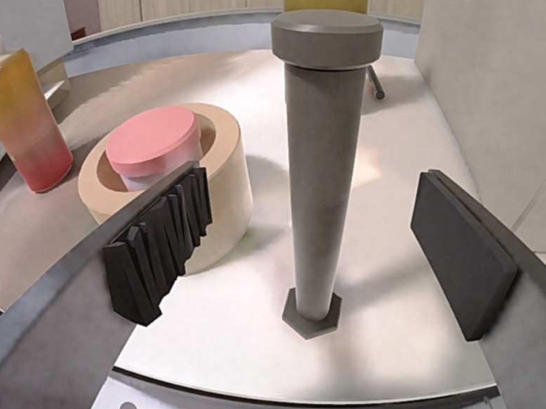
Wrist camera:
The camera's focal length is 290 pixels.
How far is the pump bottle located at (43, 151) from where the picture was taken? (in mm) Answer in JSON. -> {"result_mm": 217}
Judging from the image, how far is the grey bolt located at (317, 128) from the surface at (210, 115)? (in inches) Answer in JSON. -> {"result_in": 5.4}
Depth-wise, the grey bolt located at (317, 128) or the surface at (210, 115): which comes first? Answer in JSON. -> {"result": "grey bolt located at (317, 128)"}
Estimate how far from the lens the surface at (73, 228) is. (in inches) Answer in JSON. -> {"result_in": 8.0}
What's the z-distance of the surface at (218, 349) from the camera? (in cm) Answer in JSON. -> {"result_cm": 13.8}
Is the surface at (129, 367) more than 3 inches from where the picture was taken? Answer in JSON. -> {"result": true}
